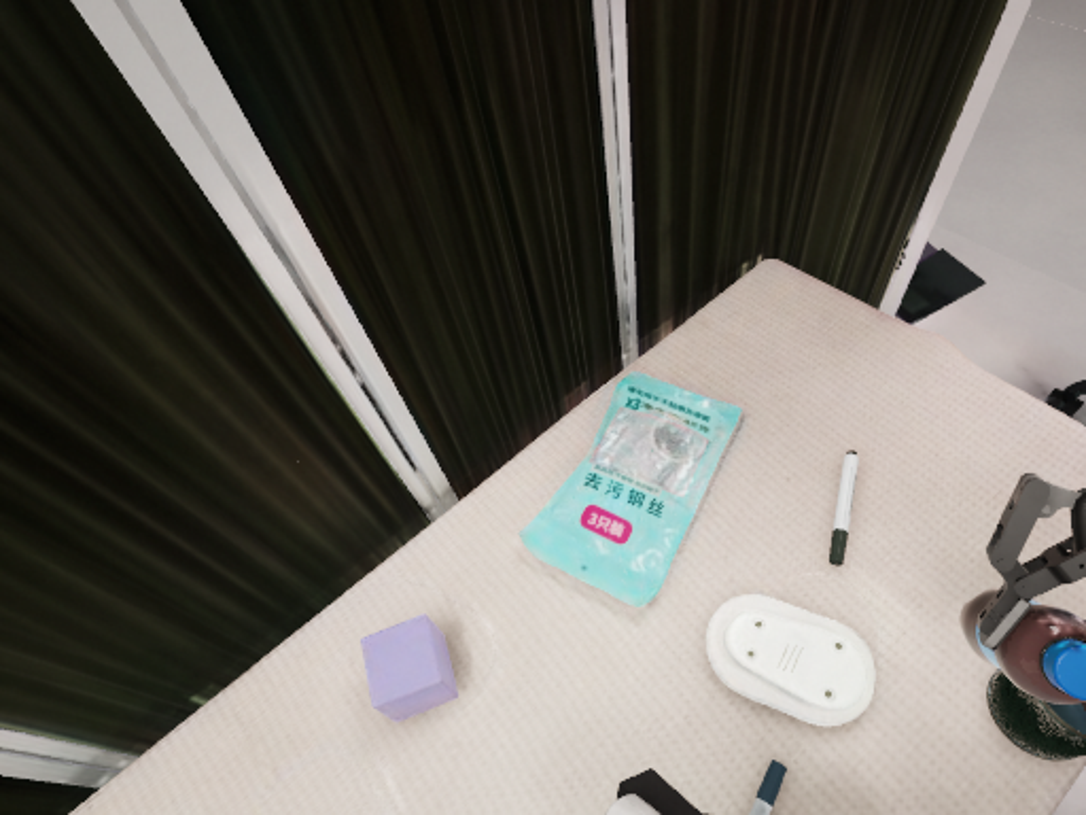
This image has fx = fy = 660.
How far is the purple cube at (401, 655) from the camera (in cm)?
66.0
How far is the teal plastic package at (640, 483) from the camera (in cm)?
77.8
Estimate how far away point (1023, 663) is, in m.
0.388
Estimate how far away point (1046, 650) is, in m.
0.373
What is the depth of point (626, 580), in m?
0.715
